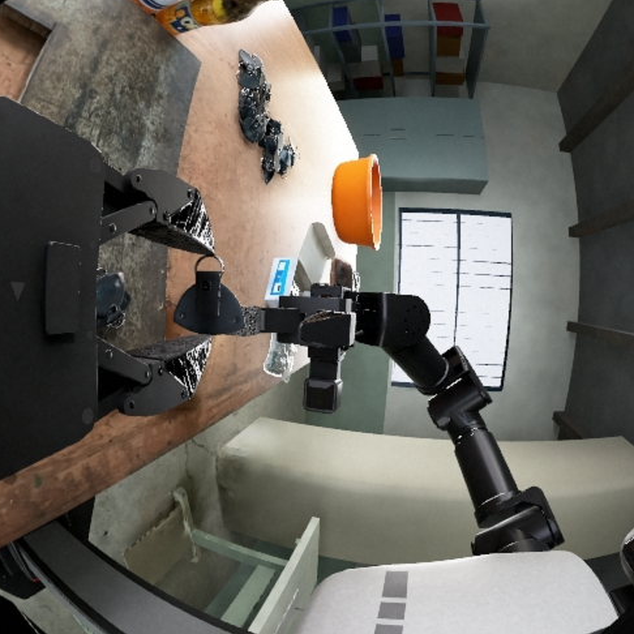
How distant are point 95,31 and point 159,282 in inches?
11.74

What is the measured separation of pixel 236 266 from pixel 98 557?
65.1 centimetres

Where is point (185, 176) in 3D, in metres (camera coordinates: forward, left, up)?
(0.378, 0.179, 0.189)

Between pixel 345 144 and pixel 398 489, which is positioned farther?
pixel 398 489

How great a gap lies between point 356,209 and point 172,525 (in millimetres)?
1716

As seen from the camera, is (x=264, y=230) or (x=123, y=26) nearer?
(x=123, y=26)

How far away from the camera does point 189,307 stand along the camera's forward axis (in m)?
0.198

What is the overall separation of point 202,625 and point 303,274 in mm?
735

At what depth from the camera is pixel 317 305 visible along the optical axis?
34.3cm

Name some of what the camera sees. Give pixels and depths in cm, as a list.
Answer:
- orange plastic tub [363,211]: 105.1 cm
- small bottle [208,4]: 22.1 cm
- riveted leather fob [215,304]: 19.3 cm

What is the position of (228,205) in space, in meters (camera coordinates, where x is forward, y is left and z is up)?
(0.489, 0.146, 0.183)

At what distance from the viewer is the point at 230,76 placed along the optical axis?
1.389ft

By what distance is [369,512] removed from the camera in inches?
59.84

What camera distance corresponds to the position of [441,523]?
140.3 centimetres

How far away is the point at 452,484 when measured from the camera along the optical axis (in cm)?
147.3

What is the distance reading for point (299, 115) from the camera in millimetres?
738

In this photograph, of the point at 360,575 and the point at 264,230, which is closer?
the point at 360,575

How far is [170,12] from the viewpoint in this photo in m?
0.231
